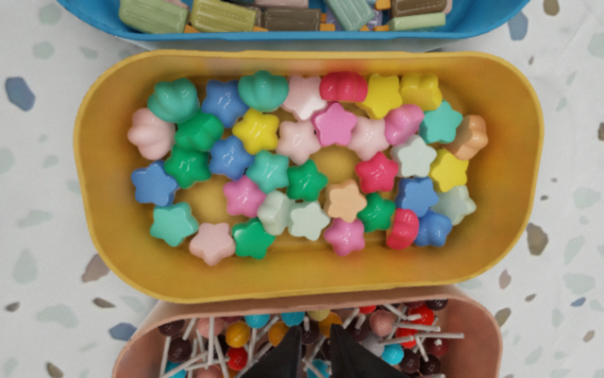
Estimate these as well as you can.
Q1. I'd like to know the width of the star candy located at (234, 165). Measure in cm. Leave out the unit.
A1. 1.9

